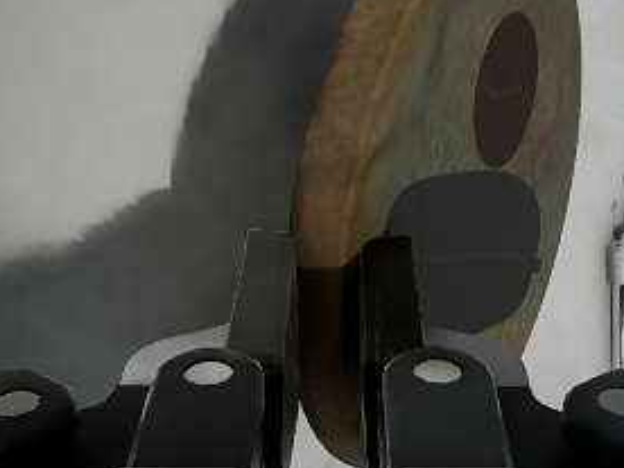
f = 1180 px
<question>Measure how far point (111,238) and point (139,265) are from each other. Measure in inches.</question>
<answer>0.3</answer>
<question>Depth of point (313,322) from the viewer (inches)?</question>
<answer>6.5</answer>
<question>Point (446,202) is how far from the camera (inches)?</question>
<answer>7.4</answer>
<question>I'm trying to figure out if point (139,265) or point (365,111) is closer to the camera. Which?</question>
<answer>point (365,111)</answer>
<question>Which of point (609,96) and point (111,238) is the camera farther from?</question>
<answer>point (609,96)</answer>
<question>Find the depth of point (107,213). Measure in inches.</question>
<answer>7.4</answer>
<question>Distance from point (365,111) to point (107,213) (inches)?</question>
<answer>2.0</answer>
